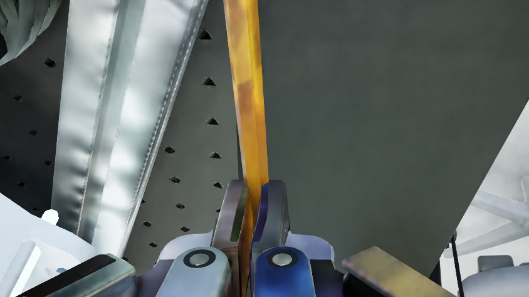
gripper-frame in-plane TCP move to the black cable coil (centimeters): 8.7 to the left / 5.6 up
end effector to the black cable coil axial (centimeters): 4.9
